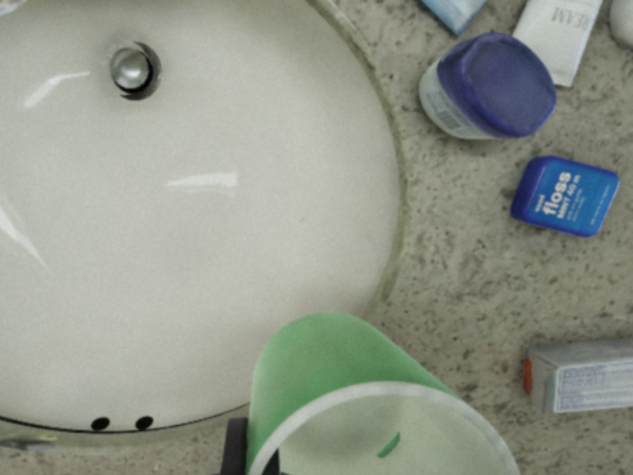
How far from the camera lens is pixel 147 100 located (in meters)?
0.35

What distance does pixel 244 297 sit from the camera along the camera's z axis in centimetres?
36.4

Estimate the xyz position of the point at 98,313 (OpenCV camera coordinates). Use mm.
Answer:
(-211, 73, 351)

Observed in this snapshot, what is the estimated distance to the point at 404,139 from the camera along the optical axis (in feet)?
0.82

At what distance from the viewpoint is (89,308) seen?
1.147ft

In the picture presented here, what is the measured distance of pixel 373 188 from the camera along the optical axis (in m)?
0.31

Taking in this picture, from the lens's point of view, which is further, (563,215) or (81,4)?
(81,4)

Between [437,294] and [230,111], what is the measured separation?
239mm

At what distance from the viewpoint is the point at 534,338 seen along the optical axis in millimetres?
293

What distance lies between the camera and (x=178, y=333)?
0.36m

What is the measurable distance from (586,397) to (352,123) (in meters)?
0.24

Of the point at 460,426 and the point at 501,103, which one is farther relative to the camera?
the point at 501,103

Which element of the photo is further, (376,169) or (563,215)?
(376,169)

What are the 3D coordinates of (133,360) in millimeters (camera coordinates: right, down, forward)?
(-173, 116, 346)

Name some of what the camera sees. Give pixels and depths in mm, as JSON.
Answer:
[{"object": "long white box", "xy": [545, 381], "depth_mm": 266}, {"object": "toiletry bottle", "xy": [480, 103], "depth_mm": 194}, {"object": "basin drain stopper", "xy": [129, 70], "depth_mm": 338}, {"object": "small blue floss case", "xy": [554, 197], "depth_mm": 254}]

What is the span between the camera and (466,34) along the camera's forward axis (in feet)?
0.79

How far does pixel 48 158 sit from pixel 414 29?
1.070 feet

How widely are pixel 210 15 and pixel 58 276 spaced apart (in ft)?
0.91
